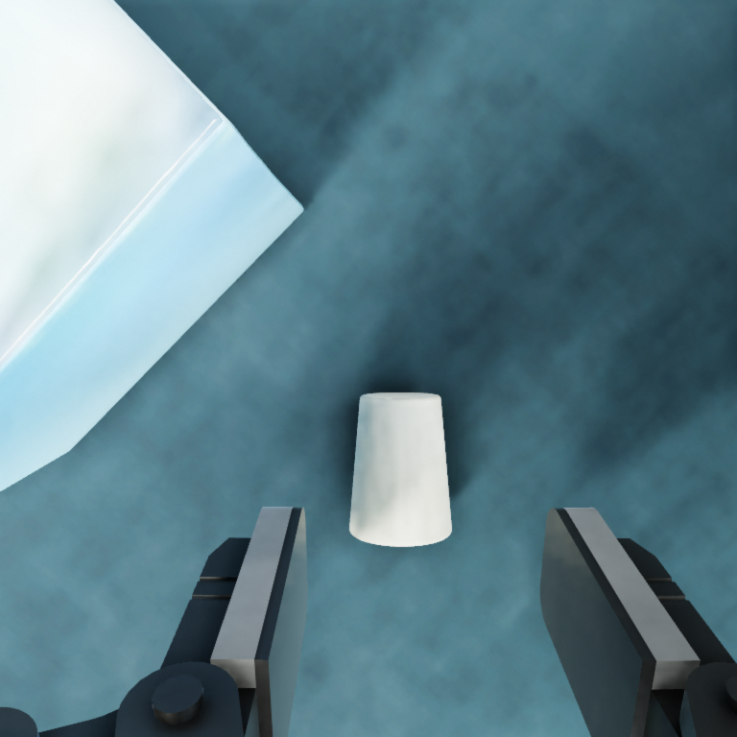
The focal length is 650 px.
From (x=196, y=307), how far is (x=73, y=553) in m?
0.064

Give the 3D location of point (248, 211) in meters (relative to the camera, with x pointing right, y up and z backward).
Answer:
(-0.017, 0.023, -0.093)

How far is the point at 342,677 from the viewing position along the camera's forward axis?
145 millimetres

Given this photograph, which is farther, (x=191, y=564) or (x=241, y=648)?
(x=191, y=564)

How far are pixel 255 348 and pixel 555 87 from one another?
7.9cm

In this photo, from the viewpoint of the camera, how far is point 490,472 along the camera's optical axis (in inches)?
5.46

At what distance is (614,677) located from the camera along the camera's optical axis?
8.1 centimetres

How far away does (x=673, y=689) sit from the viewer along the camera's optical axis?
0.074 metres

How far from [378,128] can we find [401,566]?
92 millimetres

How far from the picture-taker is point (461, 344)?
0.135 metres

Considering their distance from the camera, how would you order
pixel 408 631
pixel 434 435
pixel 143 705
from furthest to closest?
1. pixel 408 631
2. pixel 434 435
3. pixel 143 705

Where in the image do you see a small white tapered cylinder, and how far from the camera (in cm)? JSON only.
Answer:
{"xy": [413, 483], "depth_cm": 12.0}

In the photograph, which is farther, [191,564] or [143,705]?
[191,564]

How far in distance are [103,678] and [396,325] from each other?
4.04 inches

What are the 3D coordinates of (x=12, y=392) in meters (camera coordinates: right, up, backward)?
(-0.038, -0.003, -0.070)

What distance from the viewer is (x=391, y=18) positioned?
0.126 m

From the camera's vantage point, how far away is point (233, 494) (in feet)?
0.457

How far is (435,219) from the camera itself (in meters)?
0.131
